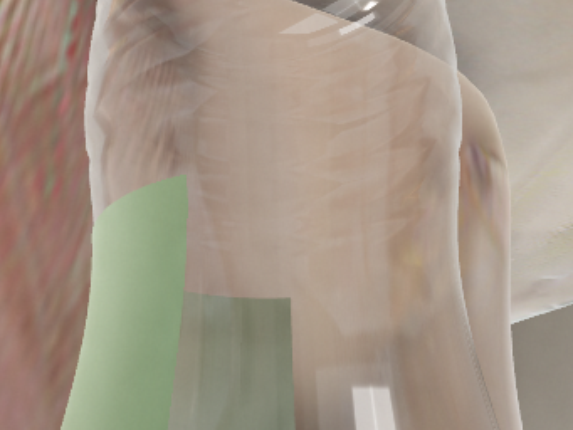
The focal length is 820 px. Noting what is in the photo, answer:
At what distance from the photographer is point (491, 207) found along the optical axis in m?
0.240

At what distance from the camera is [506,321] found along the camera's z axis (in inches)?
9.79

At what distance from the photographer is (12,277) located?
6.45 inches

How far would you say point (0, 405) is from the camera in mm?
155

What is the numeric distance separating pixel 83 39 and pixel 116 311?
0.104 metres

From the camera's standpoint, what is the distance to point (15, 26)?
183 millimetres

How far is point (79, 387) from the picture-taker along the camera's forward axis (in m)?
0.104

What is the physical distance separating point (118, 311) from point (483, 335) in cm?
15.1

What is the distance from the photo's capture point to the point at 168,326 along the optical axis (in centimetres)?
9.6

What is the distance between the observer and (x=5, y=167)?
0.171 meters

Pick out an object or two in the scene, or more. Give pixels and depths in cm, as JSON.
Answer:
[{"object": "clear plastic bottle", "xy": [214, 358], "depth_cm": 9.2}]

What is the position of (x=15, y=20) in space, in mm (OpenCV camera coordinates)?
(-62, -44, 183)

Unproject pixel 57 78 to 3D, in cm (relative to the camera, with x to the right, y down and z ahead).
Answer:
(-5.2, -3.1, 18.2)
